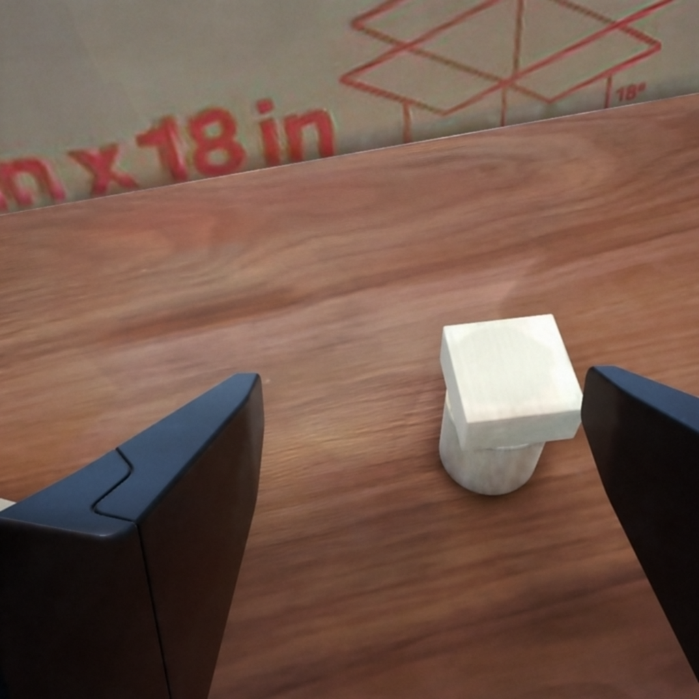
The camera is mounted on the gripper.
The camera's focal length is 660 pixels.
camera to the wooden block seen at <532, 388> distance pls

15.9 cm

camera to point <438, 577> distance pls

17.8 cm

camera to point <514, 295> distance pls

23.6 cm

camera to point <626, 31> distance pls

30.2 cm

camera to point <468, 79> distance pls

30.2 cm

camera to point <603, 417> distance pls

10.3 cm

